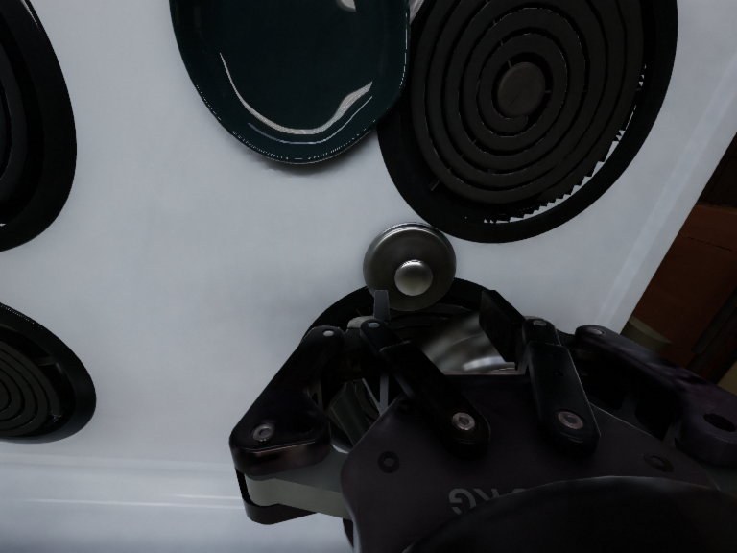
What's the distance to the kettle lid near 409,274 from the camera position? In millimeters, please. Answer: 213 mm
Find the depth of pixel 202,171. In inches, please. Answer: 8.3 in
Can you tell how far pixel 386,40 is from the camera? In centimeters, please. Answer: 17.4 cm
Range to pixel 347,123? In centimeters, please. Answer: 19.2 cm
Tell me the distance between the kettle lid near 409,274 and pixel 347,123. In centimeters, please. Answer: 10.9 cm
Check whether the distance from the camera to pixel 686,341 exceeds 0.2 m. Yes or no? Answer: Yes
